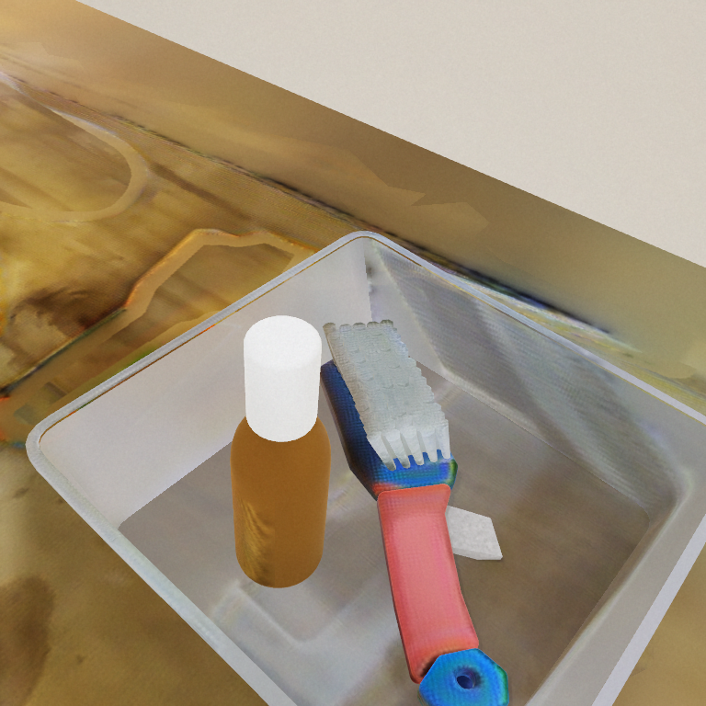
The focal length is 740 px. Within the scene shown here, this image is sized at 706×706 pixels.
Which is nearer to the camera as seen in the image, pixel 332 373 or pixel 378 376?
pixel 378 376

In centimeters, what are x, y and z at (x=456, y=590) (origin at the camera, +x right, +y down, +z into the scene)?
(3.5, 8.1, 25.1)

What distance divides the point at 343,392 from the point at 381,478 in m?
0.046

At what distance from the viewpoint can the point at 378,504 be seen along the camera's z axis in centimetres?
28.0

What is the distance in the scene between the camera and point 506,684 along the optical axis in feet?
0.752

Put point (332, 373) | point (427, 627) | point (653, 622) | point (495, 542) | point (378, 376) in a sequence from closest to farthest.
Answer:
1. point (653, 622)
2. point (427, 627)
3. point (495, 542)
4. point (378, 376)
5. point (332, 373)

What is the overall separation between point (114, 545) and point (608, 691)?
5.53 inches

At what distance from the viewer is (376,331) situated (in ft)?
1.042

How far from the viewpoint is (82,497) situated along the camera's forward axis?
22.2 centimetres

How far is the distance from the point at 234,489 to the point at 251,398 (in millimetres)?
42

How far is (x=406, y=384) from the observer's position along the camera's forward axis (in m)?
0.295

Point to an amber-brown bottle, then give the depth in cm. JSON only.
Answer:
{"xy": [264, 499], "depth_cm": 22.2}

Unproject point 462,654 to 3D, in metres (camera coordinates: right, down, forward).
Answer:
(0.035, 0.096, 0.235)

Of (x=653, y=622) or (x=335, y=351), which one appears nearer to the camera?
(x=653, y=622)

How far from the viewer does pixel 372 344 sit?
31.1cm

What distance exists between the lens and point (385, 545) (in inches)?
10.42

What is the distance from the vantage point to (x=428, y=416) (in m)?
0.283

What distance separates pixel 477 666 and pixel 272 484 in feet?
0.290
